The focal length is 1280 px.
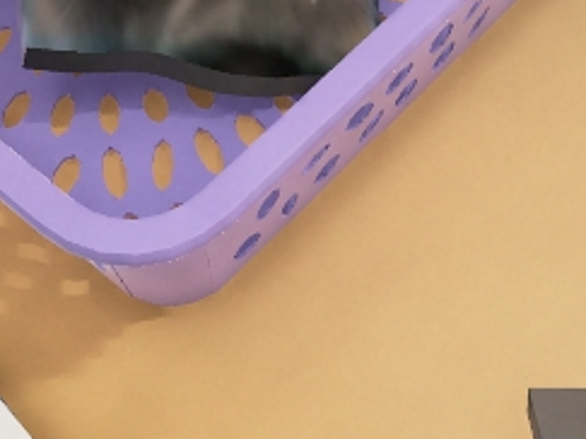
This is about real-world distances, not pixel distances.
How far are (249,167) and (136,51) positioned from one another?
0.237 ft

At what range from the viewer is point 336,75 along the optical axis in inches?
9.40

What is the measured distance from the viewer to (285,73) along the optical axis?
0.30 m

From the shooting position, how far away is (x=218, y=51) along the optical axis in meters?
0.29

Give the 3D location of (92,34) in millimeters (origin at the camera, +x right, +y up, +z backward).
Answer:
(-44, 40, -286)

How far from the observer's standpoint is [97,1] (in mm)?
285

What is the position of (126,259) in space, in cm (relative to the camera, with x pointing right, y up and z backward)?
(-2.9, -0.7, -22.3)

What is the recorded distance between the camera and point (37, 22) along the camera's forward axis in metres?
0.28

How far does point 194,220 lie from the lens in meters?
0.22

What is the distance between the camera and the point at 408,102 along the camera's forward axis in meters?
0.31

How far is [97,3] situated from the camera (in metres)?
0.28
